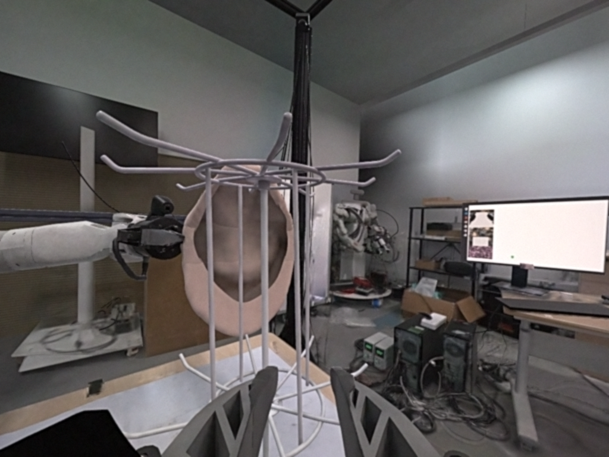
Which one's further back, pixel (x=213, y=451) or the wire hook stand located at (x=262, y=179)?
That would be the wire hook stand located at (x=262, y=179).
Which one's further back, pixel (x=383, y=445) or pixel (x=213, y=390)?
That would be pixel (x=213, y=390).
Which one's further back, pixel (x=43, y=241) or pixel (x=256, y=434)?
That would be pixel (x=43, y=241).
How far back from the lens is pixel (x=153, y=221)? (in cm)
Somewhere near 42.7cm.
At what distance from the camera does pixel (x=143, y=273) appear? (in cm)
Roughly 47.7cm.
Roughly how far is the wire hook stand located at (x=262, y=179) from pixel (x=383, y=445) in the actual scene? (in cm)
It comes to 16.9cm.
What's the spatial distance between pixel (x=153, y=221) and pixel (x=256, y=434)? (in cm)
It comes to 43.3cm.
